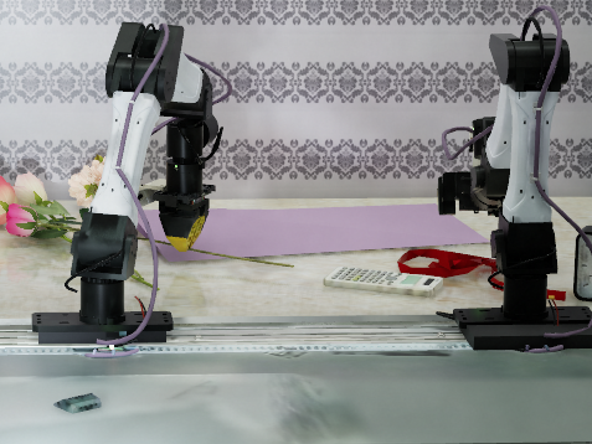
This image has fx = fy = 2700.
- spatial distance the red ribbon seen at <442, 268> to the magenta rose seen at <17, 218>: 0.68 meters
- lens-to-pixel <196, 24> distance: 4.57 meters
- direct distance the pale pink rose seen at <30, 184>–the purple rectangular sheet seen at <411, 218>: 0.64 meters
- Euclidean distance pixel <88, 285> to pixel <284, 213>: 0.77 meters
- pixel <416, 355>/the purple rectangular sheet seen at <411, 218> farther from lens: the purple rectangular sheet seen at <411, 218>
